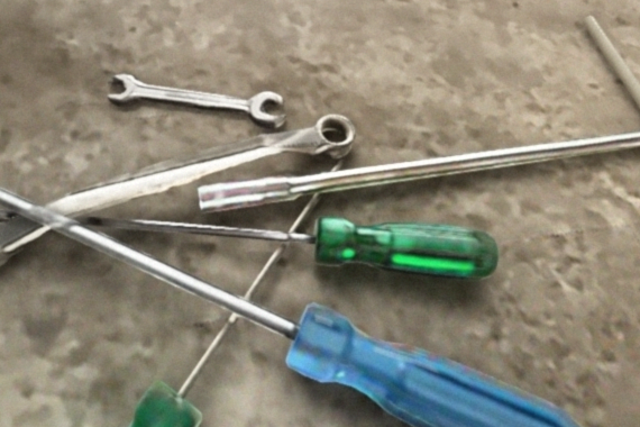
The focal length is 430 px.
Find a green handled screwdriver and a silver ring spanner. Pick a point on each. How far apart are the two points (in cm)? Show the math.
Green handled screwdriver: at (459, 244), depth ≈ 21.3 cm
Silver ring spanner: at (204, 160), depth ≈ 22.9 cm
Offset across the image ≈ 13.4 cm
Depth offset = 22.9 − 21.3 = 1.6 cm
Distance = √(offset across the image² + depth offset²) = √(13.4² + 1.6²) = 13.5 cm
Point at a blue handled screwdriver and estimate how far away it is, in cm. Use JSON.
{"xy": [445, 411], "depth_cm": 17.4}
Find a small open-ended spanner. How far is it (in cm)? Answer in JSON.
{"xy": [148, 92], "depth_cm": 26.9}
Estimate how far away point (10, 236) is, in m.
0.215
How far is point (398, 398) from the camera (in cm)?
17.9
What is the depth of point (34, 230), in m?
0.214
